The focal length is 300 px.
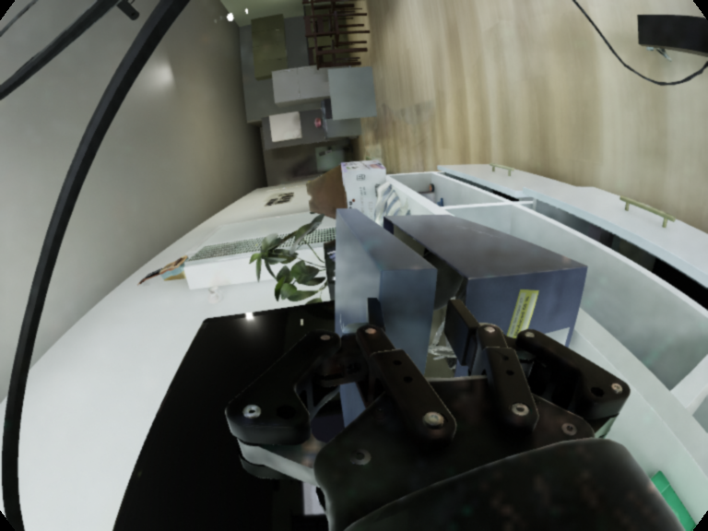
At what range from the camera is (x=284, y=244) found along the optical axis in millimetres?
1660

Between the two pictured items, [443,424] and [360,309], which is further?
[360,309]

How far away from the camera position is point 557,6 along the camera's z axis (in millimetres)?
539

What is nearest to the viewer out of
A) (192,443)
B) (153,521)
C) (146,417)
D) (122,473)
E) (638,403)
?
(638,403)

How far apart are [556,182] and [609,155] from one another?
202 millimetres

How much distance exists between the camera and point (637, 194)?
517 mm

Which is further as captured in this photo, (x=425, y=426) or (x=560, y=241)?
(x=560, y=241)

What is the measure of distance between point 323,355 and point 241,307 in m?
1.37

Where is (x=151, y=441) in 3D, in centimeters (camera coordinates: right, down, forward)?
(-38.3, 33.2, 40.0)

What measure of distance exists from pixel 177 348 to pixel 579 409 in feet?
4.30

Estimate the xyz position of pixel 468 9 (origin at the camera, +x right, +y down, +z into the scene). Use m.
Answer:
(0.583, -1.299, 1.029)

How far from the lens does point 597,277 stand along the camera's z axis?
0.36 m

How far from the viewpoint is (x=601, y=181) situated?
64.4 cm

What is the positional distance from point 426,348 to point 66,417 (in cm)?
129.6

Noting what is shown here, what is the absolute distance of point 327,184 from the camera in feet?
3.54

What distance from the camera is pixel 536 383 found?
111 millimetres

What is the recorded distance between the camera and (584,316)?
0.22 m
